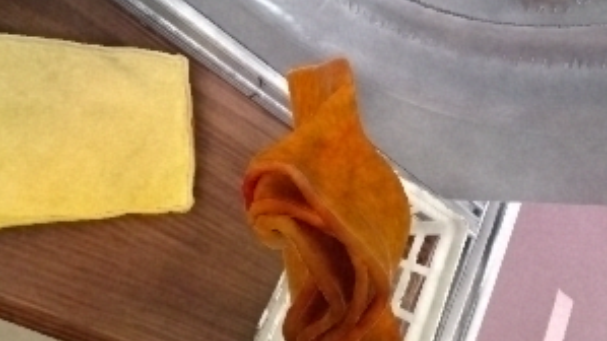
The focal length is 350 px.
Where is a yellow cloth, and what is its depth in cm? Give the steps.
Pixel: (17, 108)
Opposite edges: (74, 220), (79, 42)
Size in the image = √((79 - 74)² + (220 - 42)²) = 178 px
True size ≈ 9.6 cm
Depth = focal length · true size / size in the image = 350 · 9.6 / 178 = 18.9 cm
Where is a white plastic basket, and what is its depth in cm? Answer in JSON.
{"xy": [435, 275], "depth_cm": 23.0}
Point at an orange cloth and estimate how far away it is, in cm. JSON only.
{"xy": [325, 216], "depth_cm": 5.6}
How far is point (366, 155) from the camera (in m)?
0.077
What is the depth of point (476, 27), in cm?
15.0
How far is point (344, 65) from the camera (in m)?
0.081
